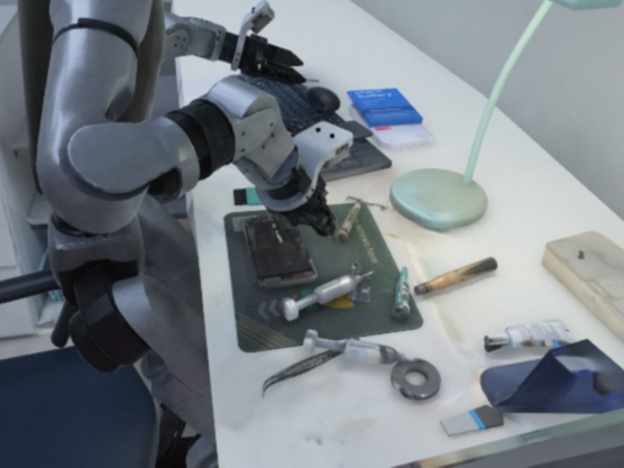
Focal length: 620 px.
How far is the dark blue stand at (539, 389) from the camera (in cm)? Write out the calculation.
Real size ≈ 12.7 cm
Endpoints: (489, 402), (622, 369)
Size in pixels = √((622 - 489)² + (402 - 369)²) = 137 px
Depth = focal length · real size / size in pixels = 620 · 12.7 / 137 = 57.5 cm
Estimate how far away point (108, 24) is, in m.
0.48
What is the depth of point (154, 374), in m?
0.79
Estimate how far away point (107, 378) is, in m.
0.96
